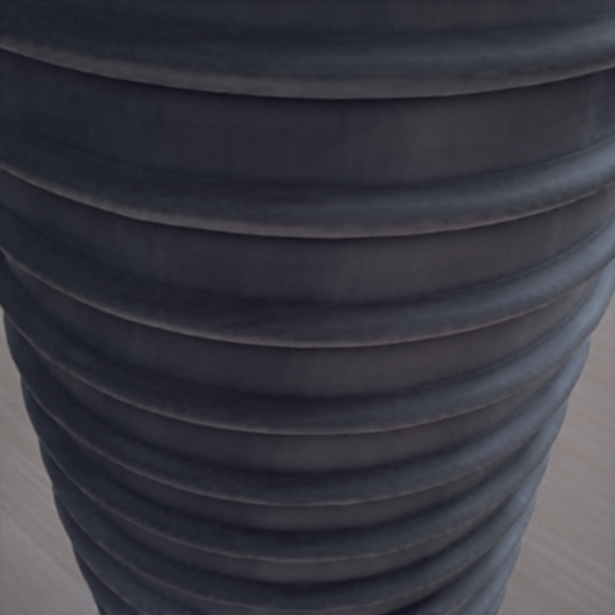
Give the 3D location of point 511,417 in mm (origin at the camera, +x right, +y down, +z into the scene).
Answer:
(25, 13, 90)

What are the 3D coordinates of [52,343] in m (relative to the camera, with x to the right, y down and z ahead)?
(-0.028, 0.004, 0.081)

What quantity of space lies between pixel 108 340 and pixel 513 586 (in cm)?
21.4

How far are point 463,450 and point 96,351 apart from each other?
43 mm

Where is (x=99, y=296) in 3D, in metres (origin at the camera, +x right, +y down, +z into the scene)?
(-0.019, -0.001, 0.069)

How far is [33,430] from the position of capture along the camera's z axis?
30.0 cm

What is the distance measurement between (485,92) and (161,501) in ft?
0.204

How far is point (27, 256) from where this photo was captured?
2.88 inches

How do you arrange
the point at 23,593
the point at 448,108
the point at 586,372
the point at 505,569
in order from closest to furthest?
1. the point at 448,108
2. the point at 505,569
3. the point at 23,593
4. the point at 586,372

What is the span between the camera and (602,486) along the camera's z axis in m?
0.283

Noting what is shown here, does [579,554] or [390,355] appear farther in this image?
[579,554]

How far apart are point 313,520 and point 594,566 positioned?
0.669 feet

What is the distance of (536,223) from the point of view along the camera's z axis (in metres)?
0.069

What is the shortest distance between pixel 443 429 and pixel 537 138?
3.6 centimetres

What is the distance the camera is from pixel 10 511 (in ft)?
0.882

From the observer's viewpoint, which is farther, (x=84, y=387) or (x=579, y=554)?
(x=579, y=554)

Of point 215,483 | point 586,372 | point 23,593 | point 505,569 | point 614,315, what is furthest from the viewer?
point 614,315

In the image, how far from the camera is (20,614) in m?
0.237

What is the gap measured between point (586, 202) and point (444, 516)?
1.68 inches

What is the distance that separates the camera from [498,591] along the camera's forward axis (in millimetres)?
124

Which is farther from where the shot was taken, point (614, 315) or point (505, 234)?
point (614, 315)

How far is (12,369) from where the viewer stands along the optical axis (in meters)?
0.329

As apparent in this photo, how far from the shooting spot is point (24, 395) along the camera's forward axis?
107 millimetres
